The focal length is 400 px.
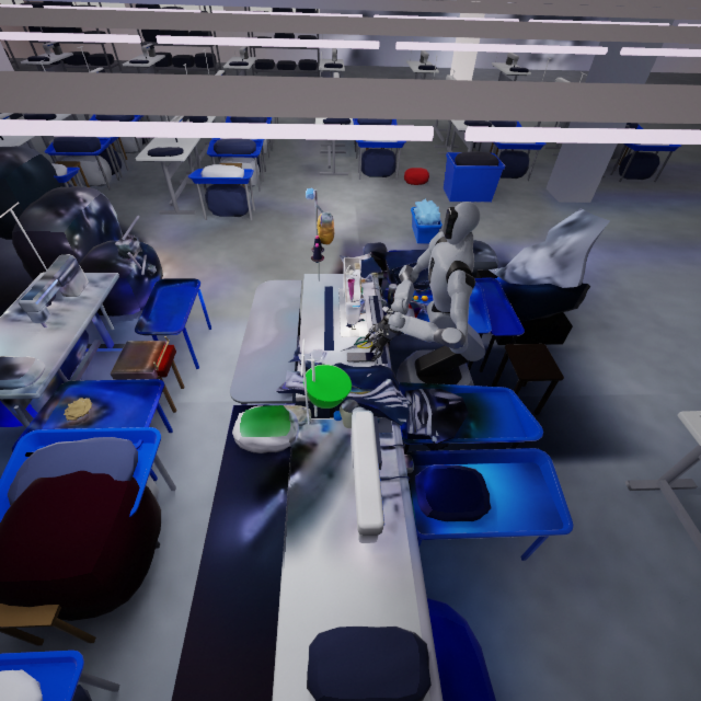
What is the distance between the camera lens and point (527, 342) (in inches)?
136.40

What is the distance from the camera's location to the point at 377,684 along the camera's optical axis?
1.237 metres

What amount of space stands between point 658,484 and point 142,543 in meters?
2.962

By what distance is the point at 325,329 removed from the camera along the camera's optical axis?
8.219 ft

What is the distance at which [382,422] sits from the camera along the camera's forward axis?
2014mm

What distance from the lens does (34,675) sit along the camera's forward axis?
1458 millimetres

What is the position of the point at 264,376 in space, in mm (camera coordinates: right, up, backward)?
(-486, -145, -2254)

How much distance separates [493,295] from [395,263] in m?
0.865

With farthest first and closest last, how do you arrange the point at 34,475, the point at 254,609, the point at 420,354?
the point at 420,354
the point at 34,475
the point at 254,609

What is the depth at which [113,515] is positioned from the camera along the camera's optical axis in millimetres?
1791

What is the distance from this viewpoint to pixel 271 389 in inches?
86.07

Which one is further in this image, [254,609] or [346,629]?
[254,609]

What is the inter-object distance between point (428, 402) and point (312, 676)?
143.7 cm

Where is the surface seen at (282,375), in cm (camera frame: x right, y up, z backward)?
(-38.8, -14.0, -226.3)

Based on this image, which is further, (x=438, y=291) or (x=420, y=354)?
(x=420, y=354)

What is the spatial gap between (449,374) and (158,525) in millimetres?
2006

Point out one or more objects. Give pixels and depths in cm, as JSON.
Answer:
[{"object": "navy strap", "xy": [328, 297], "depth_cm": 274.0}, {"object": "stool", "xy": [526, 355], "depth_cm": 278.5}, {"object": "bright green tapered disc", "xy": [332, 377], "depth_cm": 189.7}, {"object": "blue tray", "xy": [494, 424], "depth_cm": 229.9}]

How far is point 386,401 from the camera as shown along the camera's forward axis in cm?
206.0
